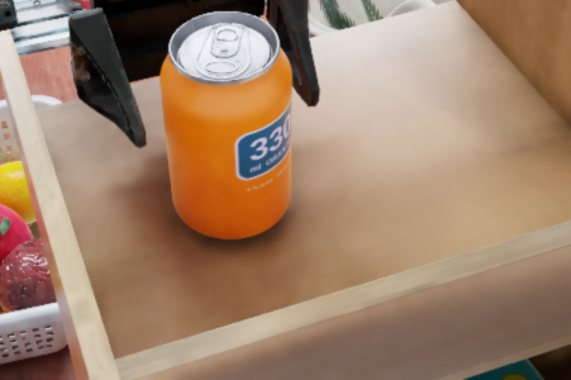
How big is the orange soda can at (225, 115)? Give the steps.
Real size ≈ 12.1 cm
Endpoints: (225, 11), (225, 239)
Apparent size = 239 − 11 = 228 px
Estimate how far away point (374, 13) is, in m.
0.888
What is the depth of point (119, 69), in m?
0.531
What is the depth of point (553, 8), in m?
0.575
